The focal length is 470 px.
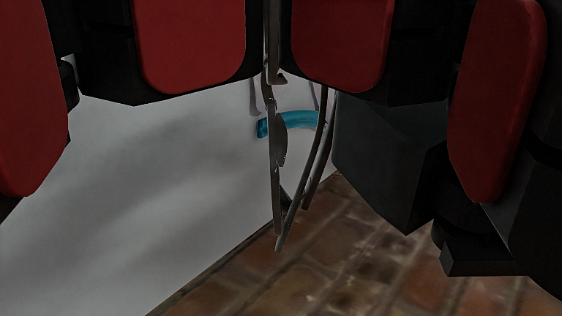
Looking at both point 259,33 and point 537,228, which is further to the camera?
point 259,33

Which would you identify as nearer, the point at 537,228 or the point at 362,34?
the point at 537,228

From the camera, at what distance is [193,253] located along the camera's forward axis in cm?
47.2

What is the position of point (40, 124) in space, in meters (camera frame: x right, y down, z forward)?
(-0.043, -0.006, 0.083)

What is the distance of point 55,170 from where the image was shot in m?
0.308

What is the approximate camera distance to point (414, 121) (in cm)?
15.2

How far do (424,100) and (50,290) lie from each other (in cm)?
30.9

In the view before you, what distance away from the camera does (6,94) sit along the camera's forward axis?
0.236 feet

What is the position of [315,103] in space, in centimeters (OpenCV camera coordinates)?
(4.6, -7.2, 62.0)

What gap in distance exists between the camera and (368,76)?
117 mm

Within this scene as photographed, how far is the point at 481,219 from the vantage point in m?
0.145

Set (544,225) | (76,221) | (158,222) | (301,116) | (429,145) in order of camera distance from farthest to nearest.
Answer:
1. (301,116)
2. (158,222)
3. (76,221)
4. (429,145)
5. (544,225)

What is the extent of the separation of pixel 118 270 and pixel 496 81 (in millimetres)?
369

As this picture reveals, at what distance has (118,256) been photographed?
1.250ft

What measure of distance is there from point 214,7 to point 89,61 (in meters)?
0.034

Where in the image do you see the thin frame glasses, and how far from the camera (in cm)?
(271, 8), 13.0 cm

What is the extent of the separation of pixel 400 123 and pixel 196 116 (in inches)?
11.43
